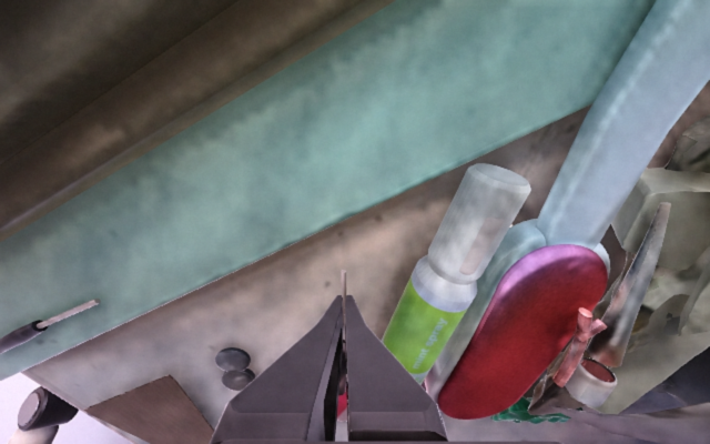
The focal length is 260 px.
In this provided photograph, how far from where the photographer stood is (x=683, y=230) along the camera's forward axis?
107 millimetres

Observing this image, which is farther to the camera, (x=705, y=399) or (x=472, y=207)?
(x=705, y=399)

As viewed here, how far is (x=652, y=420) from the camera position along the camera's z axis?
0.108m

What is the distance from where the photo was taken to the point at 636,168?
0.313 feet

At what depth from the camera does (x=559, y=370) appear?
0.132 meters

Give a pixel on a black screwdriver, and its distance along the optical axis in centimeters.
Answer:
(18, 335), 12.6 centimeters

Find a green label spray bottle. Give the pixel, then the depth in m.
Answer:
(446, 295), 0.113 m

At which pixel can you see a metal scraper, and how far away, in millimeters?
(166, 413), 181 millimeters

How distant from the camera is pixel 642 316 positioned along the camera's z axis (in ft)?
0.415

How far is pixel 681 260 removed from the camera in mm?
113

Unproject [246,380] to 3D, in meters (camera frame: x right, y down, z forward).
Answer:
(-0.071, 0.104, 0.172)

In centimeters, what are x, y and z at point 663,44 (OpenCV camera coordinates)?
(9.0, -5.1, 7.6)

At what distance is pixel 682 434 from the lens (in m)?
0.110

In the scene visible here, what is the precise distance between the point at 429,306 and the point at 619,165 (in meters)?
0.088

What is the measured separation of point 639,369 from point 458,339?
102 mm

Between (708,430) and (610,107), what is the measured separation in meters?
0.127

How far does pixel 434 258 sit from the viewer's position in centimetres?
11.6

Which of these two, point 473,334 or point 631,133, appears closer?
point 631,133

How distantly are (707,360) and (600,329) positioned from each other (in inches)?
4.90

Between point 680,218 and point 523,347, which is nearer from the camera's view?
point 680,218
